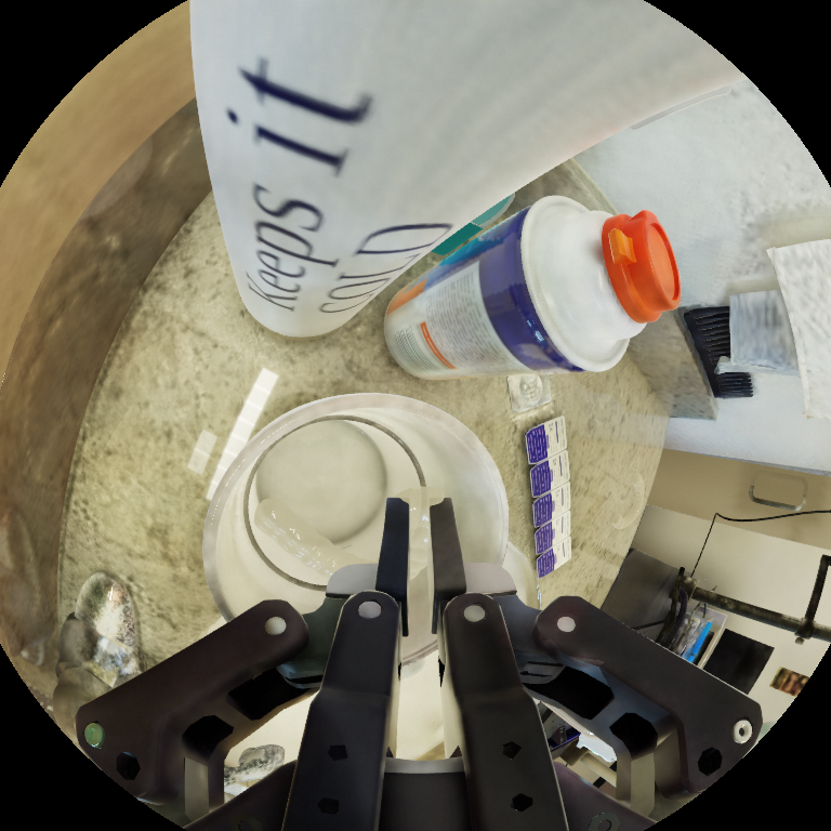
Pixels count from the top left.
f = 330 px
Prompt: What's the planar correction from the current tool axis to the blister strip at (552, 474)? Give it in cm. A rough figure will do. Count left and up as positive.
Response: (-11, -7)

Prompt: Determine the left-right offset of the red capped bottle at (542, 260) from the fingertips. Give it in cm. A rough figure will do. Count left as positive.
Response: -4

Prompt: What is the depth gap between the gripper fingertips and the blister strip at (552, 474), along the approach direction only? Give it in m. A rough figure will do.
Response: 0.13

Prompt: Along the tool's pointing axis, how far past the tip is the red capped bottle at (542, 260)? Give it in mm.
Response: 13

